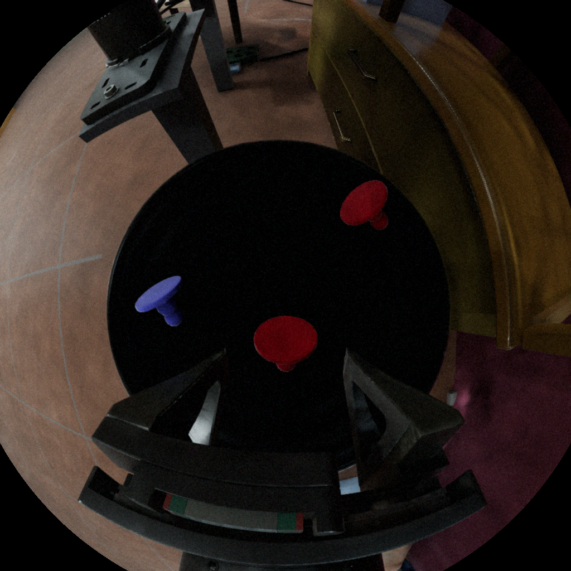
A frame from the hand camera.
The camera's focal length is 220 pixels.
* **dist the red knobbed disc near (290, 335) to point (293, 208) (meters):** 0.100
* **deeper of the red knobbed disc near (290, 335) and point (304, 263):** point (304, 263)
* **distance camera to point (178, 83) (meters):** 0.096
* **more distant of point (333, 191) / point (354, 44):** point (354, 44)
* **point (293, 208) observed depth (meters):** 0.174
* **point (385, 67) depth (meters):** 0.174
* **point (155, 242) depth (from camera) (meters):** 0.169
